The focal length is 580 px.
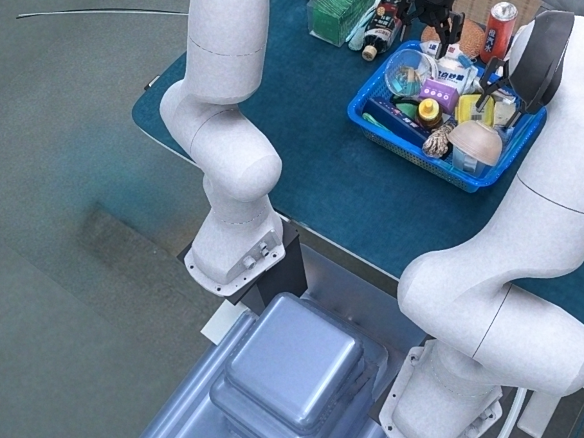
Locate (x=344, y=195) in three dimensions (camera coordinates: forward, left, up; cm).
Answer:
(126.8, -11.4, 5.2)

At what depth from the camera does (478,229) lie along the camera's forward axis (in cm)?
119.7

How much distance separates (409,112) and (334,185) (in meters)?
0.234

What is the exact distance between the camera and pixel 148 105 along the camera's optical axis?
1.450 m

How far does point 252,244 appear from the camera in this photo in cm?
113.3

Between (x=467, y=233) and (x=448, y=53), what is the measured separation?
0.408 m

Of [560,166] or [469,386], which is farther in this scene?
[469,386]

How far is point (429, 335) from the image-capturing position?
1089 mm

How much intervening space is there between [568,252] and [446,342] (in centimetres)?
19.8

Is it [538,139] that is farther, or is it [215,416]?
[215,416]

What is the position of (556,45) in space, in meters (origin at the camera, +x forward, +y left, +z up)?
(0.643, -0.290, 0.190)

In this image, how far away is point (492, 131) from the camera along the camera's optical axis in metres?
1.173

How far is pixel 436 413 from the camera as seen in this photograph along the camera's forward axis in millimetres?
938

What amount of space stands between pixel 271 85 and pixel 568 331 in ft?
3.153

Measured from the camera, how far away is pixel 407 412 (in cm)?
96.4

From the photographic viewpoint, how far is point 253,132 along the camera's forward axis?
894mm

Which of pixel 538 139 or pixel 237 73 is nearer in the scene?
pixel 538 139
